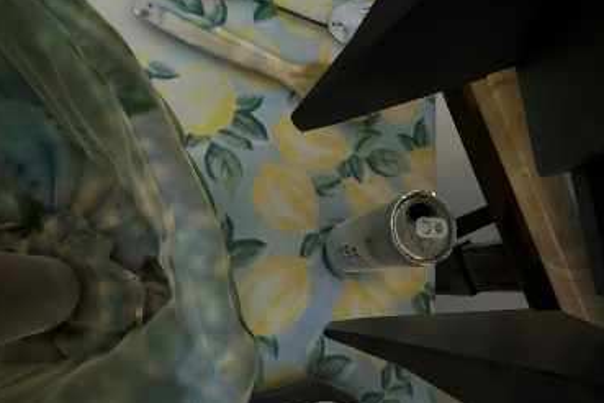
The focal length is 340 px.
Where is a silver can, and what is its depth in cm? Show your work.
Location: (414, 233)
Endpoints: (387, 201), (394, 268)
Size in pixels = sqrt((394 - 387)**2 + (268 - 201)**2) = 67 px
True size ~ 5.2 cm
Depth = focal length * true size / size in pixels = 340 * 5.2 / 67 = 26.4 cm
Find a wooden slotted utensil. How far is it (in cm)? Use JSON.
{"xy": [156, 7], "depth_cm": 34.1}
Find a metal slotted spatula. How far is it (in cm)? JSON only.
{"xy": [351, 18], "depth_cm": 42.1}
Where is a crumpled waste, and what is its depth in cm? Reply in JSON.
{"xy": [107, 280], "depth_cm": 27.5}
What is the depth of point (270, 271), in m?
0.360
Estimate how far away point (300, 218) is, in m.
0.378
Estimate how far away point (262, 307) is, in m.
0.353
